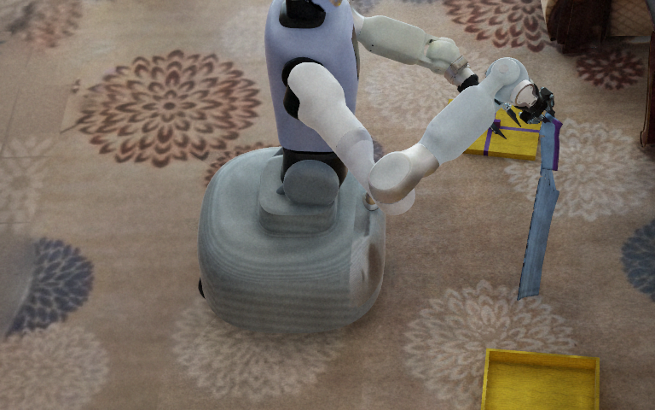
Using depth, how far is pixel <484, 389> from pixel <599, 118>? Use a full sentence. A straight line from pixel <484, 389> to pixel <599, 118> would be 1.20 metres long.
Looking at this photo, what's the depth of pixel <540, 223>? Use a full sentence. The distance between the lens and pixel <540, 223> is 3.50 metres.
how far away is pixel <472, 243> from the camera in this shot
Use a full sentence. Measured from the camera, pixel <472, 243> is 3.83 metres away.
How far is pixel <540, 223> to pixel <326, 225>? Use a full sentence. The estimated distance from pixel <326, 225> to pixel <540, 223> is 0.55 metres.
closer one? pixel <484, 389> / pixel <599, 118>
Use a full sentence. Weighing pixel <484, 389> against pixel <599, 118> for camera distance, the nearer is pixel <484, 389>.
